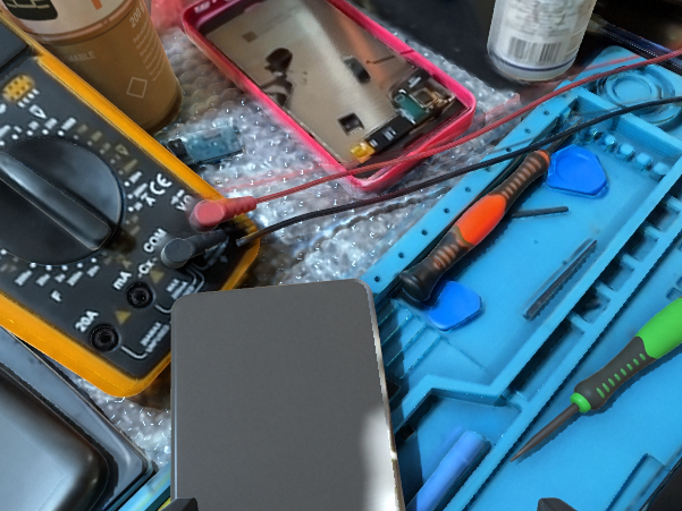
Depth reading at the white solvent bottle at pixel (533, 27)?
[a] 88 mm
[b] 259 mm
[c] 151 mm
[b]
Camera distance of the blue pick at pixel (461, 305)?
[a] 218 mm
[b] 133 mm
[c] 81 mm
[a]
Is the separation between the spot at pixel (479, 263) and the camera under 520 mm?
[a] No
[b] Yes
[b]
The spot at pixel (396, 386) vs the spot at pixel (598, 195), which is nearer the lens?
[a] the spot at pixel (396, 386)
[b] the spot at pixel (598, 195)
[a]
In this picture, how far from the camera is the spot at pixel (118, 423)?
[a] 206 mm
[b] 103 mm
[c] 415 mm
[a]
